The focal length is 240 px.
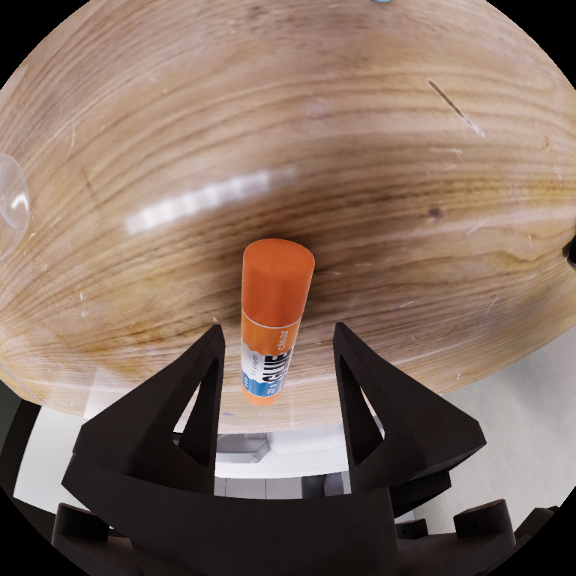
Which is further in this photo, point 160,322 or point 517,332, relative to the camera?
point 517,332

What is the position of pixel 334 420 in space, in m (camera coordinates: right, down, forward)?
(0.050, 0.141, 0.226)

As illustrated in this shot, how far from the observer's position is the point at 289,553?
0.022 metres

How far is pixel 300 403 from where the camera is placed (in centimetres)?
19.3

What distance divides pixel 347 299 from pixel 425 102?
0.101 m

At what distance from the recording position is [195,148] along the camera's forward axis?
0.075 m

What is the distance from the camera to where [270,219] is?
0.312 feet

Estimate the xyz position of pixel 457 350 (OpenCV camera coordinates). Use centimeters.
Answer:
(14.4, 5.3, 16.4)

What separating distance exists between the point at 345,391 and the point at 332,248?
62 mm

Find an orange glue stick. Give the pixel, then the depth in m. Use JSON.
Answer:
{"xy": [271, 370], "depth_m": 0.112}

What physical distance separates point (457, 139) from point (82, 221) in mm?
179

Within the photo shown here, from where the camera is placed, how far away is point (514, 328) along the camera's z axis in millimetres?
158

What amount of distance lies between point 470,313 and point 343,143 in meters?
0.145

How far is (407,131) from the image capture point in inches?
2.85

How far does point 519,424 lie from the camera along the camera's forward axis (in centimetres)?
47.4

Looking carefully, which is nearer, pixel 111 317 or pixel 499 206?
pixel 499 206

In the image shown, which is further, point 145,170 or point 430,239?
point 430,239

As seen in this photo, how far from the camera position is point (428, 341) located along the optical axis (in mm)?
151
